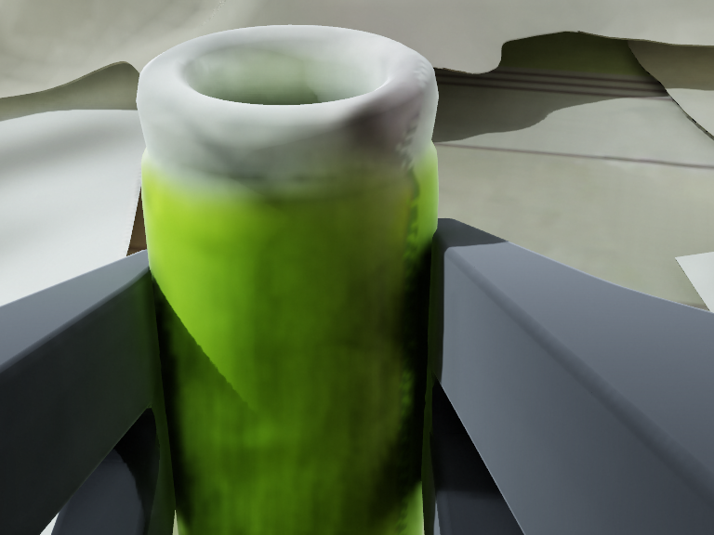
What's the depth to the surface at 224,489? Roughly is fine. Along the camera's viewing axis, the surface at 224,489 is 0.08 m out.
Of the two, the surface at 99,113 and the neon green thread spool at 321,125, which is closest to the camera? In the comparison between the surface at 99,113 and the neon green thread spool at 321,125, the closer to the camera is the neon green thread spool at 321,125.
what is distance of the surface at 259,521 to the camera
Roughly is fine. The camera's distance to the surface at 259,521 comes out to 0.08 m.
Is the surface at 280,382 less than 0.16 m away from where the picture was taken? Yes
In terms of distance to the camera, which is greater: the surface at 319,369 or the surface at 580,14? Looking at the surface at 319,369 and the surface at 580,14, the one further back is the surface at 580,14.
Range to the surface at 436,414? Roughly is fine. The surface at 436,414 sits 0.08 m from the camera.
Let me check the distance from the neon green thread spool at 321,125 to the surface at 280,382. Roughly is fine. The 3D distance between the neon green thread spool at 321,125 and the surface at 280,382 comes to 0.02 m.
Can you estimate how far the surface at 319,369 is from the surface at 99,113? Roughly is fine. A straight line from the surface at 99,113 to the surface at 319,369 would be 0.22 m long.
